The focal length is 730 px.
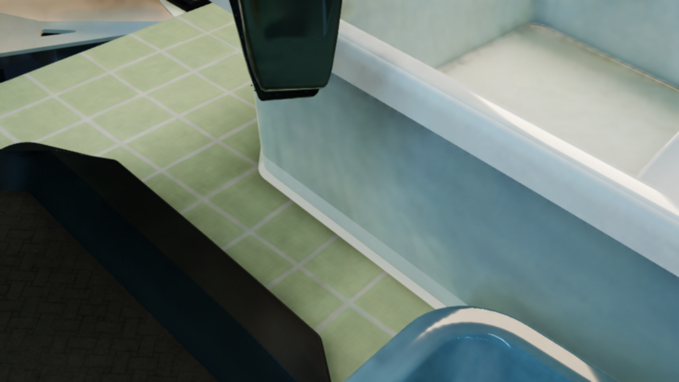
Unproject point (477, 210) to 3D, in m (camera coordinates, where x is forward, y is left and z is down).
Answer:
(0.341, -0.065, 0.009)

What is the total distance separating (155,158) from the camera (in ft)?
1.585

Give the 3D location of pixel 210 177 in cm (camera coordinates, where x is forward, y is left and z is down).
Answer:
(47.3, 8.4, -0.9)

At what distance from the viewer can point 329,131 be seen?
1.304 feet

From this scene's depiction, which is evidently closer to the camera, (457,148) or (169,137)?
(457,148)

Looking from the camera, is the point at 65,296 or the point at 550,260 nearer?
the point at 550,260

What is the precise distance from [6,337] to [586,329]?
27.7 cm

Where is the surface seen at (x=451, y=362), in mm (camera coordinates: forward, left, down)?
(278, -43, 65)

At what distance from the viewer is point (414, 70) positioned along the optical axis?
0.308 metres

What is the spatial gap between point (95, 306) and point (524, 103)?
1.160 ft

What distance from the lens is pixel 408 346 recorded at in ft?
0.877

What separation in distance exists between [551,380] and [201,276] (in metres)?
0.178

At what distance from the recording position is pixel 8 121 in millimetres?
499

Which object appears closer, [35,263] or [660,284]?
[660,284]

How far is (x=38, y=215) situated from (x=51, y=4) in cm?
28.7

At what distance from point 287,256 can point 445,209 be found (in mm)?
111

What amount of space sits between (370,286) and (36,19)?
15.59 inches

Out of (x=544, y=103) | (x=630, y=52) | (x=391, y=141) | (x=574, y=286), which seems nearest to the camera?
(x=574, y=286)

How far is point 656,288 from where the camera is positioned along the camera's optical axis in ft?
0.941

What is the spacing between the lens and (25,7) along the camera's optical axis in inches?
24.88

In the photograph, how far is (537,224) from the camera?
1.040 feet

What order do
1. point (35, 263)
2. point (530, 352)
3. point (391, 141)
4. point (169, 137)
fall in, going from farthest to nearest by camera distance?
1. point (169, 137)
2. point (35, 263)
3. point (391, 141)
4. point (530, 352)

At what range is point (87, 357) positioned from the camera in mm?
355
